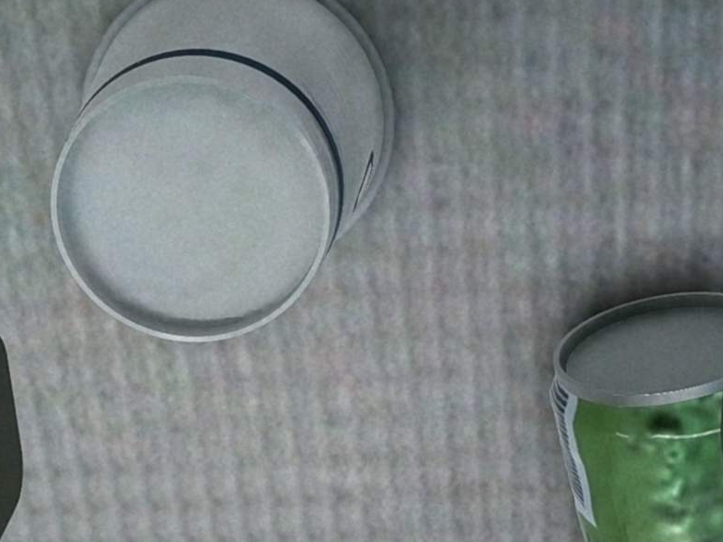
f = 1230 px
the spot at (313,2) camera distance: 0.28 m
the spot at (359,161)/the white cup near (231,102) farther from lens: the spot at (359,161)
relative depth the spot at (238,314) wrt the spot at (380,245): -0.08 m
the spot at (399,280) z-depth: 0.31 m
